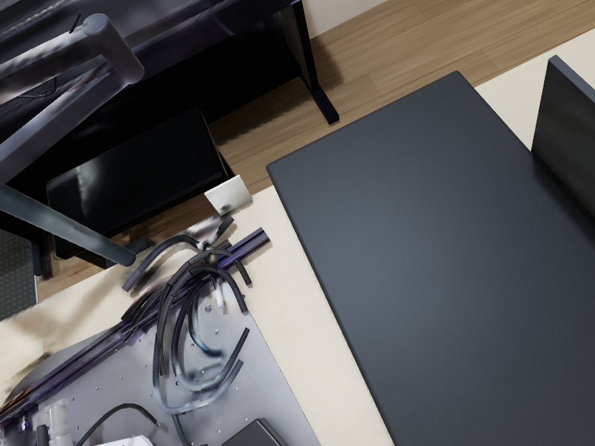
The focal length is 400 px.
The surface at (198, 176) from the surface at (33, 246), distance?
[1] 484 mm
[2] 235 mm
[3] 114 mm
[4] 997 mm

4

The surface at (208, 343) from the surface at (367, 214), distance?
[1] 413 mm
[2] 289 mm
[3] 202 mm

2

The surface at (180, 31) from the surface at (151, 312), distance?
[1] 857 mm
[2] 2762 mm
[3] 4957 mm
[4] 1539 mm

1

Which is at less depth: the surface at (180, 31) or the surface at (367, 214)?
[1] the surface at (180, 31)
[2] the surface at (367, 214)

2

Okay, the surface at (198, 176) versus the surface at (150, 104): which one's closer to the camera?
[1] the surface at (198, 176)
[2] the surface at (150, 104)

1

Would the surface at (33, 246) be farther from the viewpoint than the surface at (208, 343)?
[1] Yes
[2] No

1

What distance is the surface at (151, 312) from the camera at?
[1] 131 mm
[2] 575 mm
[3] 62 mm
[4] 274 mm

2

